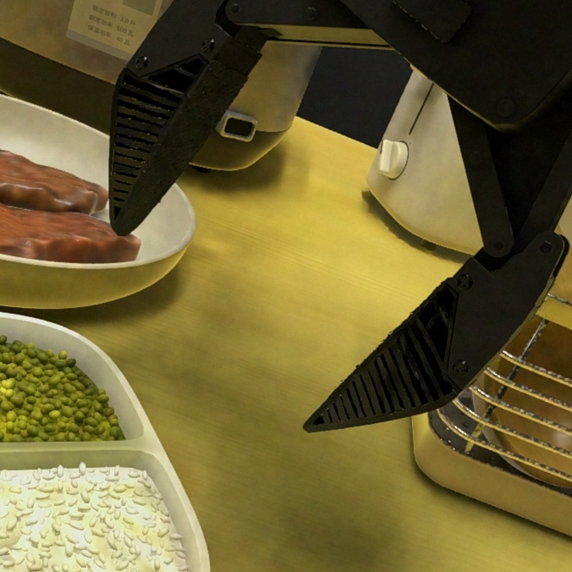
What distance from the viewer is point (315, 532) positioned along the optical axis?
12.28 inches

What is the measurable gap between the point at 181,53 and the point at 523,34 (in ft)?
0.36

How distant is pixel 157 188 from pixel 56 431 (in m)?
0.09

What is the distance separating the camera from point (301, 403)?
39.2 centimetres

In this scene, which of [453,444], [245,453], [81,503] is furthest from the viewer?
[453,444]

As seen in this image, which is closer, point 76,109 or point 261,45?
point 261,45

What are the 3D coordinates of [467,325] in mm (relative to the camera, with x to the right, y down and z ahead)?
(52, 11, 238)

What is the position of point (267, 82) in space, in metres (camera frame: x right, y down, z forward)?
(-0.013, -0.138, 0.576)

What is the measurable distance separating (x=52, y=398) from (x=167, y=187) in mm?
90

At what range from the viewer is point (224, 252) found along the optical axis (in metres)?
0.52

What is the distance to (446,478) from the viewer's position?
36.5 cm

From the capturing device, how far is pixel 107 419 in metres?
0.31

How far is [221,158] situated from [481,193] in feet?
1.28

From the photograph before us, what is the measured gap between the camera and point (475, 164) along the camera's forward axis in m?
0.24

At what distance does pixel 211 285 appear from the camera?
0.47 meters

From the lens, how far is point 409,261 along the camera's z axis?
24.83 inches

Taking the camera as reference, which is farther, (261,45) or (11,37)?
(11,37)
